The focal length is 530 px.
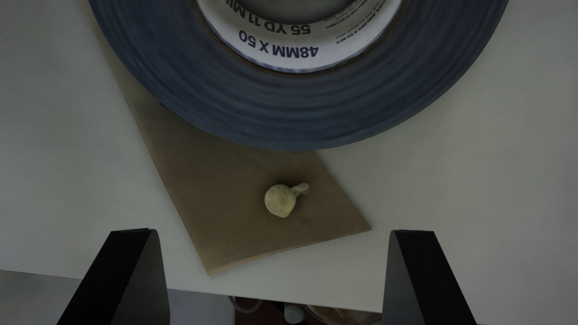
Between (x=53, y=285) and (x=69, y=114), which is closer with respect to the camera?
(x=69, y=114)

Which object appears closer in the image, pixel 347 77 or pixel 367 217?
pixel 347 77

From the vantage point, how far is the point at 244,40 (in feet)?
0.707

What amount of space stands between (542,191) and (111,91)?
251 millimetres

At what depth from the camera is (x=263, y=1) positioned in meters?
0.244

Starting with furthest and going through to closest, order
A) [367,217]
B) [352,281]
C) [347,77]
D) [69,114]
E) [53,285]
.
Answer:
[53,285] > [352,281] > [367,217] > [69,114] > [347,77]

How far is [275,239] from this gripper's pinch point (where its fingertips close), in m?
0.235

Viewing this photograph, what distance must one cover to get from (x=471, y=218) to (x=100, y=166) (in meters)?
0.220

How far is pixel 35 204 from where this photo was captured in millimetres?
299

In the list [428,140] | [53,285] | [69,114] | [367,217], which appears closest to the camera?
[69,114]

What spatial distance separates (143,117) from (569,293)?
1.013ft

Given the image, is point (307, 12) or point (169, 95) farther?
point (307, 12)

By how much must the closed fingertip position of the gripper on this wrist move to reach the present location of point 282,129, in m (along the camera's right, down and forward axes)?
(0.001, -0.032, 0.134)

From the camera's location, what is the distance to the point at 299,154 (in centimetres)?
28.9

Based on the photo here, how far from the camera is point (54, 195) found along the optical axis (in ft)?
0.972

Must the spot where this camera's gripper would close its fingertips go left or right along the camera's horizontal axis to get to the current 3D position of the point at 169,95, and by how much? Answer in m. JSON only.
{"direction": "left", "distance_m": 0.044}

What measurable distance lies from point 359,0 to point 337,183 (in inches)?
4.26

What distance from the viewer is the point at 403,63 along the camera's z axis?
20.7cm

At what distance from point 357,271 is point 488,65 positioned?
153 millimetres

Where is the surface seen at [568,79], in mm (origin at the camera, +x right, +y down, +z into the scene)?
(146, -43, 277)

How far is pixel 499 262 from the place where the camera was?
0.348 metres

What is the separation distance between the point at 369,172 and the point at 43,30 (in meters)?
0.181

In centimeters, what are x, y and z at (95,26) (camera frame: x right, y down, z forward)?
(-8.8, -6.2, 24.3)

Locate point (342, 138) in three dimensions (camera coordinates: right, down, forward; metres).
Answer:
(0.023, -0.010, 0.226)

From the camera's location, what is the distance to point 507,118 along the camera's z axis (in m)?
0.287

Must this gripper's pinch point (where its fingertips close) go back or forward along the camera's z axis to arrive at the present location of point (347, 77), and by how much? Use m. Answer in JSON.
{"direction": "forward", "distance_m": 0.121}

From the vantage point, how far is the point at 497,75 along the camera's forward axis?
0.273 metres
